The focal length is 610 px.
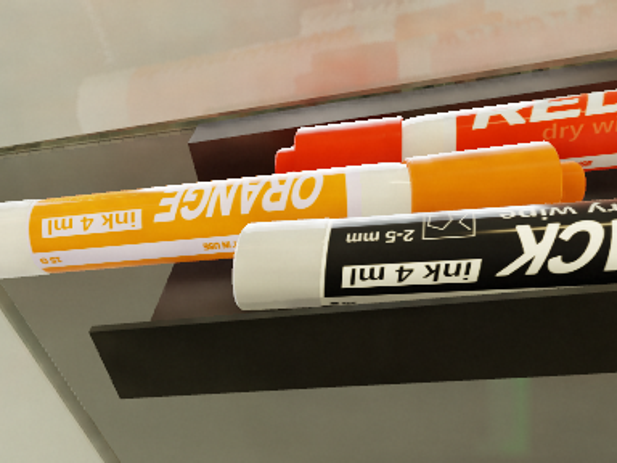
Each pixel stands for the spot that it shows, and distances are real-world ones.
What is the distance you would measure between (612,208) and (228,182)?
71mm

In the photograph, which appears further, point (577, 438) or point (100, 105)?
point (577, 438)

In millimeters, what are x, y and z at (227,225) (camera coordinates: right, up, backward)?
(-16, 1, -124)

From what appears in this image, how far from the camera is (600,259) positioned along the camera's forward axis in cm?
9.3

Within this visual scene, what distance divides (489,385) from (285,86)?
0.131m

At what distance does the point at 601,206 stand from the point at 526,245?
13mm

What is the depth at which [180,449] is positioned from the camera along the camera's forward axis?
26.2 cm

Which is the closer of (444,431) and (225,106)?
(225,106)

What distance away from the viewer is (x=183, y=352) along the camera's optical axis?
10.2 centimetres

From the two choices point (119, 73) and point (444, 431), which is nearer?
point (119, 73)

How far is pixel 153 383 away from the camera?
0.350ft

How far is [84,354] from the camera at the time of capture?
230 mm

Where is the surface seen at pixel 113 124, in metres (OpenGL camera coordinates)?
(-0.053, 0.029, -0.166)

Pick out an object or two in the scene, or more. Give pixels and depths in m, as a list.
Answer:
- orange marker (60, 233): 0.132 m

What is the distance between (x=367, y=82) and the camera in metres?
0.153

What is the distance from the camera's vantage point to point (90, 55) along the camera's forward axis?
15.4 cm

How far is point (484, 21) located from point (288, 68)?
0.047m

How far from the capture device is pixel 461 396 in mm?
224
